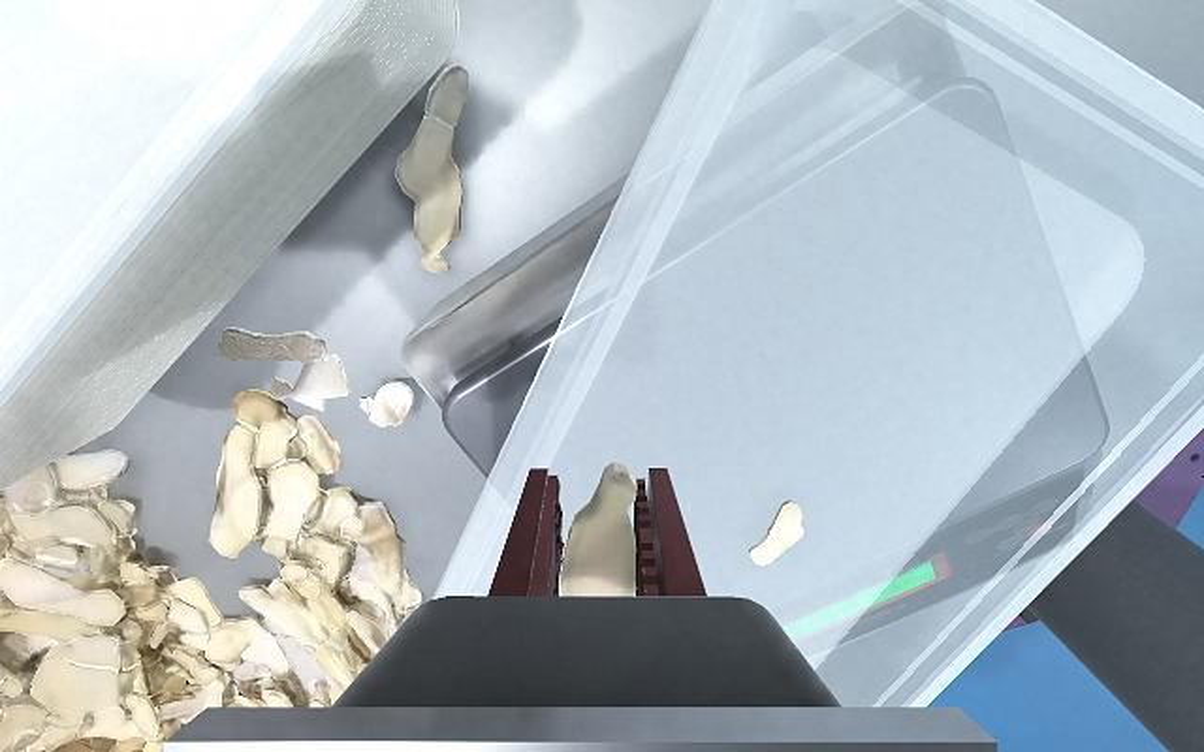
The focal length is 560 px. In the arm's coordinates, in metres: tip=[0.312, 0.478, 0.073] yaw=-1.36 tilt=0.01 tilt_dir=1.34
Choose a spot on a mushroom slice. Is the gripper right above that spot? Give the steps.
Mushroom slice: pixel (431, 177)
Going straight down, the gripper lands at: (601, 398)
Gap right in the picture ~ -0.070 m
Gap up in the picture ~ 0.061 m
Picture right, in the arm's axes = (cos(yaw), sin(yaw)) = (cos(-1.36), sin(-1.36)) = (0.209, -0.978)
Picture up, in the arm's axes = (-sin(yaw), cos(yaw)) = (0.978, 0.209)
Move = gap right * picture right + gap up * picture up = -0.070 * (0.209, -0.978) + 0.061 * (0.978, 0.209) = (0.045, 0.081) m
New position = tip + move = (0.312, 0.478) + (0.045, 0.081) = (0.357, 0.559) m
Distance to move = sqrt(0.045**2 + 0.081**2) = 0.093 m
Lined up (within 0.02 m)? 0.093 >= 0.02, so no
